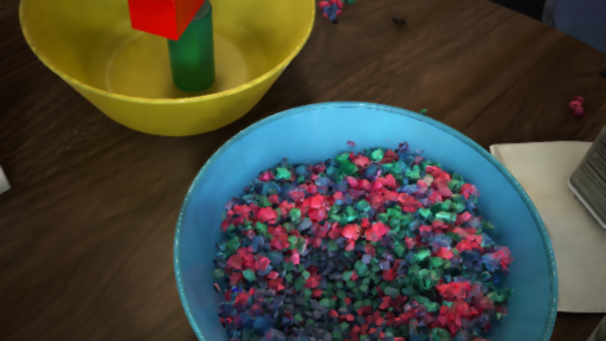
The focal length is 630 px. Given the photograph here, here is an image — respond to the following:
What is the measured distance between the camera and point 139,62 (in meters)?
0.437

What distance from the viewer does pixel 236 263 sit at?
0.311 m

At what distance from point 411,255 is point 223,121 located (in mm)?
145

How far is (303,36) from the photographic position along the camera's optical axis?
0.376 m

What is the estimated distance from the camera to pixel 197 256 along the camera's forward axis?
29.6 cm

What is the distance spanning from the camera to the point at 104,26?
0.441 metres

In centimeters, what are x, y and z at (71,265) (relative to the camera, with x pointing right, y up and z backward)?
(-12.6, -5.2, -34.5)

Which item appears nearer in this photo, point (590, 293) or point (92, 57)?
point (590, 293)

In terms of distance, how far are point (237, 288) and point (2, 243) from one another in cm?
14.2

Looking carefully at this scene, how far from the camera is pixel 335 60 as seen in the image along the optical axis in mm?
461

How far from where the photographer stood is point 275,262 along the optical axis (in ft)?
1.023

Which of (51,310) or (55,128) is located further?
(55,128)

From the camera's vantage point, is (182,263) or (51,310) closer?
(182,263)

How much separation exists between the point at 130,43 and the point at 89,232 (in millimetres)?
154

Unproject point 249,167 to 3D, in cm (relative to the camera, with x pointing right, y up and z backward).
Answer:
(-2.8, 0.2, -33.3)

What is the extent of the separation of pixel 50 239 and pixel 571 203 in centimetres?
30.9

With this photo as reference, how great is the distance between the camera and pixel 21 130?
0.399 meters
